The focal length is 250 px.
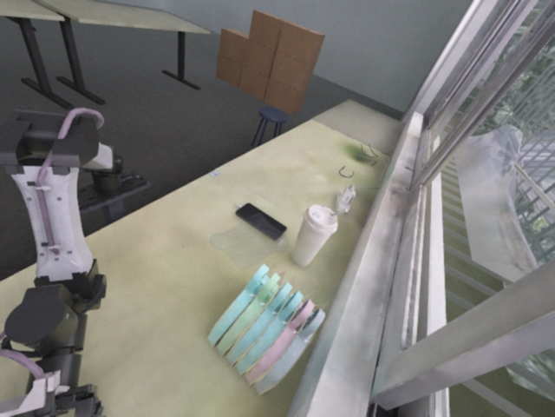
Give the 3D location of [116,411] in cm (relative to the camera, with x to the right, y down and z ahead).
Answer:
(-25.9, 32.5, 39.6)

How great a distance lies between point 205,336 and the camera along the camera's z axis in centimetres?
51.2

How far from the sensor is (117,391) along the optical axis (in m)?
0.414

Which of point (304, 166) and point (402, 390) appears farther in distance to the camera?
point (304, 166)

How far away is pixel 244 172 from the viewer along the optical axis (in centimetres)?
100.0

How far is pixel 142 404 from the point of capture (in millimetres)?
411

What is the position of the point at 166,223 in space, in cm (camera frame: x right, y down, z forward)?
(-31.7, 4.3, 70.2)

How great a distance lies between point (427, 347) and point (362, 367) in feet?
0.460

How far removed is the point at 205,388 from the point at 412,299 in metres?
0.416

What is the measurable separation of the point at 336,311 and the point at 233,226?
38.7cm

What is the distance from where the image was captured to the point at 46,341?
1.015ft

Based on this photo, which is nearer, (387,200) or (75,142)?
(75,142)

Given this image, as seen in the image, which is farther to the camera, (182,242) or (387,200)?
(387,200)

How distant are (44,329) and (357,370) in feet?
1.477

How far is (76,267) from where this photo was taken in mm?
385

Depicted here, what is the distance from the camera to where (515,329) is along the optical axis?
220 millimetres

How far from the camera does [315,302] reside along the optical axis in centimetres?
64.0

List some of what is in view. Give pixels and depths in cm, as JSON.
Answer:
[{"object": "white cup", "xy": [308, 241], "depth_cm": 63.4}, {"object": "clear plastic bag", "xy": [260, 234], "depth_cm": 75.0}]
